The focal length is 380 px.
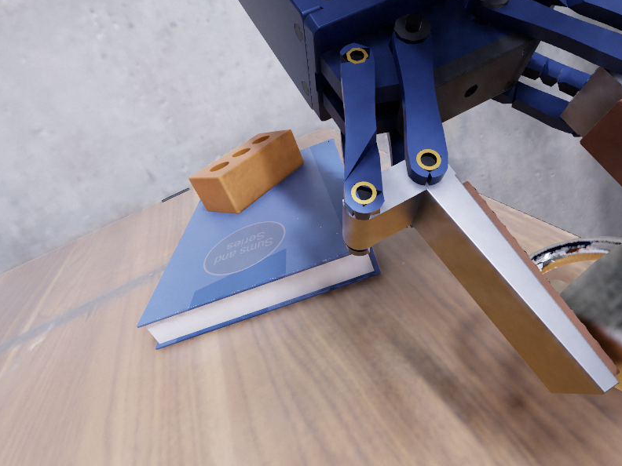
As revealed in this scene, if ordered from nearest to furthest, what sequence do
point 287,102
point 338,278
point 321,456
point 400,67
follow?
point 400,67, point 321,456, point 338,278, point 287,102

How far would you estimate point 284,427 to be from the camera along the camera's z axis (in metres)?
0.178

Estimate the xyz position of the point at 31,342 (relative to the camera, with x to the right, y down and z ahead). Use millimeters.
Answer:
(-239, 95, 344)

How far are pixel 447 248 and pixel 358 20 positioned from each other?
6.9 centimetres

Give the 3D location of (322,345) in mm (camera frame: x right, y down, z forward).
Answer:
(7, 63, 212)

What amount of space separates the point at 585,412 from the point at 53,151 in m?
0.600

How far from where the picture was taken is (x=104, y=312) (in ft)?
1.118

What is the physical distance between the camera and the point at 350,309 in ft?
0.746

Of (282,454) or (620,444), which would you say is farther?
(282,454)

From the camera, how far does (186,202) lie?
522 mm

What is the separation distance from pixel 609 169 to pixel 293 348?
0.171 meters

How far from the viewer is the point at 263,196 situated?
0.367 metres

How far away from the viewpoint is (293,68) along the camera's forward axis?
0.139 m

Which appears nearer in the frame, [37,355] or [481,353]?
[481,353]

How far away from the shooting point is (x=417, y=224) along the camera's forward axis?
0.109 metres

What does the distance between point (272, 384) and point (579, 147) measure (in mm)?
857

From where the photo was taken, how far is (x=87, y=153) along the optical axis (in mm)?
524

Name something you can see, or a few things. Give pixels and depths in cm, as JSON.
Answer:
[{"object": "brown block", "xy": [221, 183], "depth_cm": 33.7}, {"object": "blue book", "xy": [251, 255], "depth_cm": 27.7}]
